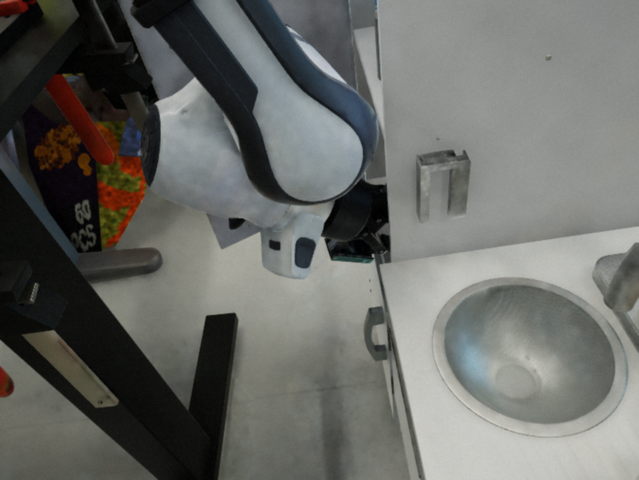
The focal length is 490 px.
Q: Please report the distance between the lens and the grey sink bowl near (567, 357). Round it.
A: Around 0.47 meters
Q: Okay, point (422, 87) versus point (461, 297): which one's closer to the camera?
A: Point (422, 87)
Q: Give an estimate of the distance between point (214, 323) and the grey sink bowl near (567, 357). Round it.
A: Around 0.71 meters
Q: Tell me how much more distant point (27, 198) is than point (376, 39). Round it.
A: Around 0.59 meters
Q: closer to camera: point (334, 335) or point (144, 441)?
A: Point (144, 441)
